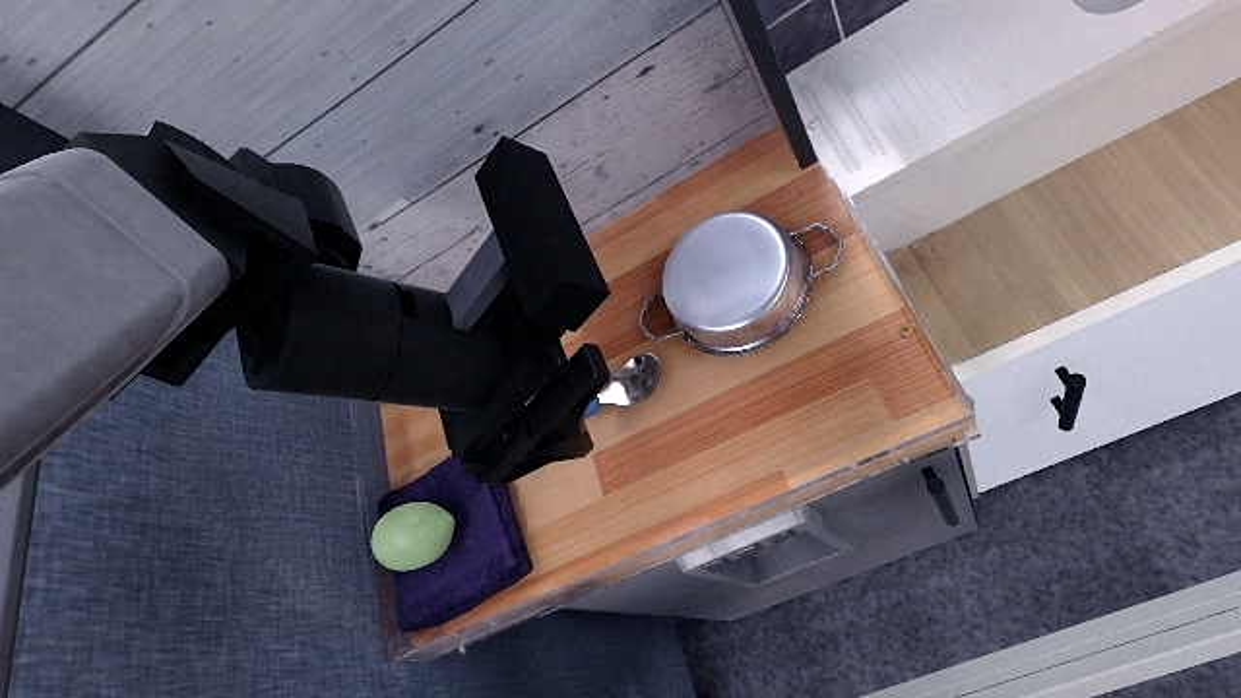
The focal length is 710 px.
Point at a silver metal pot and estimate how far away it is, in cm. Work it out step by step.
Location: (710, 268)
Endpoints: (724, 356), (756, 213)
Apparent span = sqrt((756 - 724)**2 + (356 - 213)**2) = 147 px
Real span ~ 9.4 cm
Distance = focal length * real span / apparent span = 710 * 9.4 / 147 = 45.4 cm
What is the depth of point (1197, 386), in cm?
72.3
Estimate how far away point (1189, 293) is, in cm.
48.5
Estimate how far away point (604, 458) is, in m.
0.48
